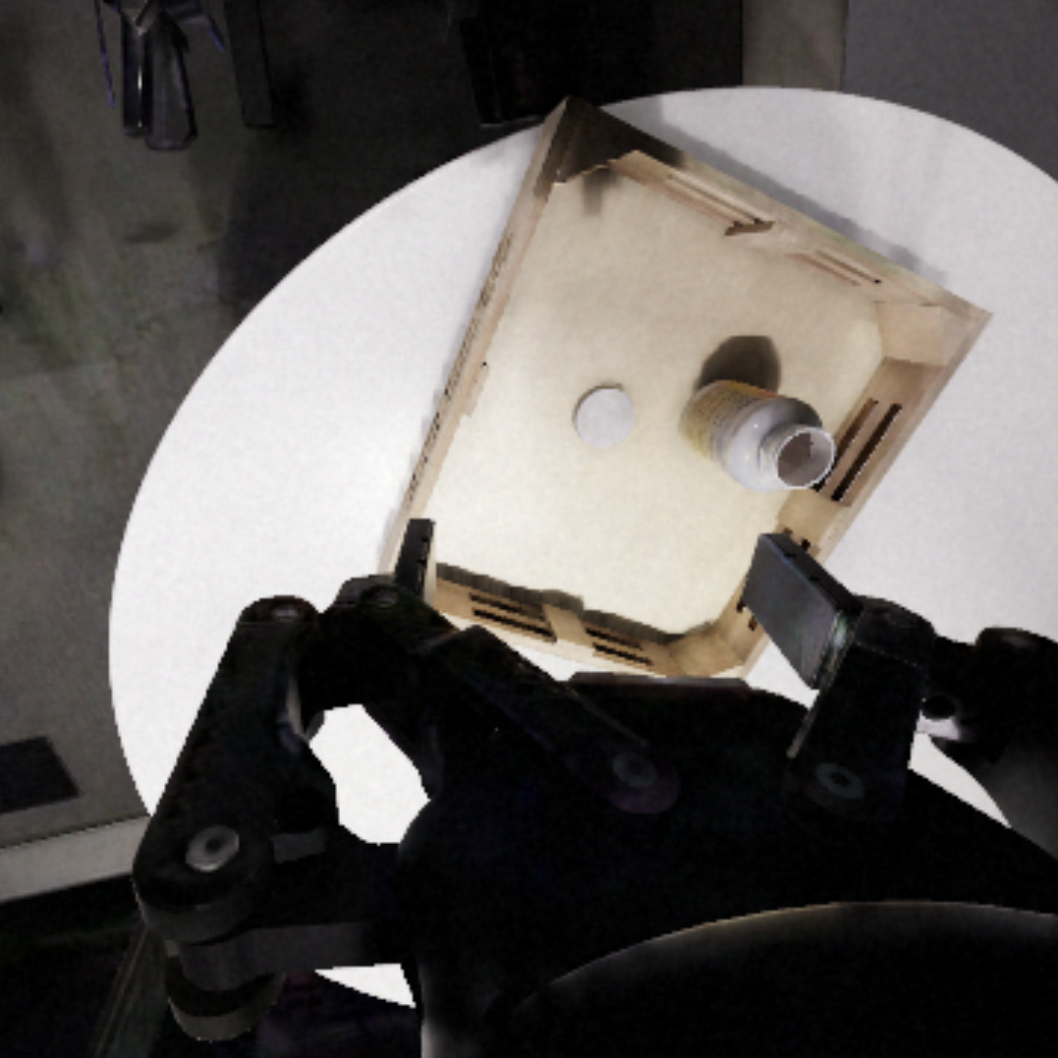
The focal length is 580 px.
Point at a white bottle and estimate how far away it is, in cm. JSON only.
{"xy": [738, 428], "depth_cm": 33.1}
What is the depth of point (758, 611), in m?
0.151
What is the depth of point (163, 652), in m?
0.441
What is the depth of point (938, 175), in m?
0.354
